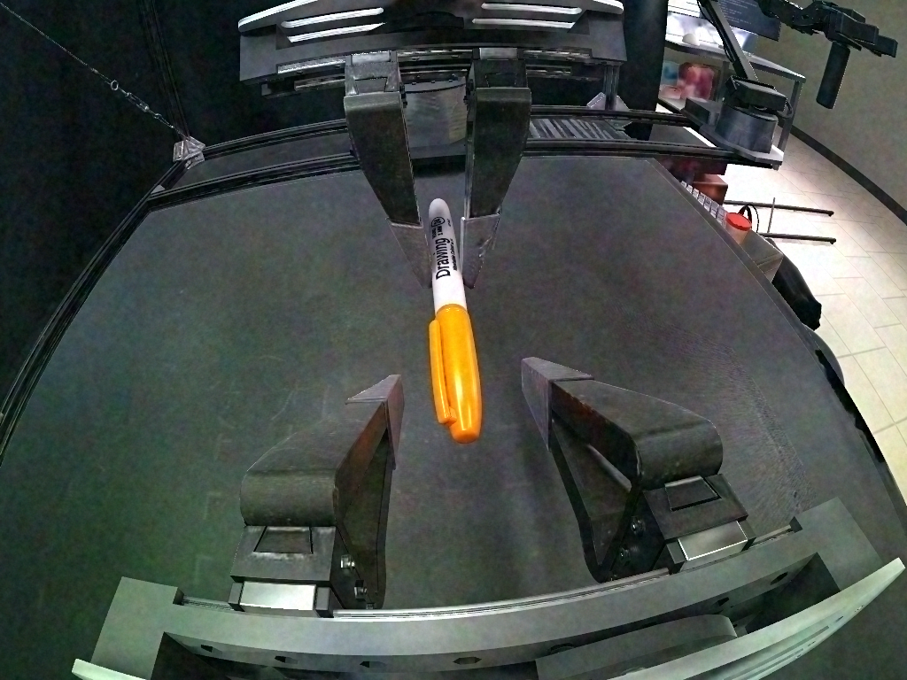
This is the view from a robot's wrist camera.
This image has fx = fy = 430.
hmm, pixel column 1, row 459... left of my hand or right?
left
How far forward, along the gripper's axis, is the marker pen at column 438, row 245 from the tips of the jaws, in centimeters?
6.1 cm
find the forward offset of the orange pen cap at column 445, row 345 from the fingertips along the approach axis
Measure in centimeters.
0.5 cm
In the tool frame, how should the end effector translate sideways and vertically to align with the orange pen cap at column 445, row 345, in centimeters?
0.6 cm to the left, then 1.2 cm up
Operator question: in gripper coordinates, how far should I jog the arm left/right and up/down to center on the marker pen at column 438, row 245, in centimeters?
0.6 cm to the left, then 2.8 cm up
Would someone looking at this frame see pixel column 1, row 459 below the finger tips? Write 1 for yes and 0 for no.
1
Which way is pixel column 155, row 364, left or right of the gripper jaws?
left
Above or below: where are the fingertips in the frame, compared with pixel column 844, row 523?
above
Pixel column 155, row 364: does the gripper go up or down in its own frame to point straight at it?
down
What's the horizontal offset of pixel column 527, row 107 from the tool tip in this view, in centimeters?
2.4 cm to the right
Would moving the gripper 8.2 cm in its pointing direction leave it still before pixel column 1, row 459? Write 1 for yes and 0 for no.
0
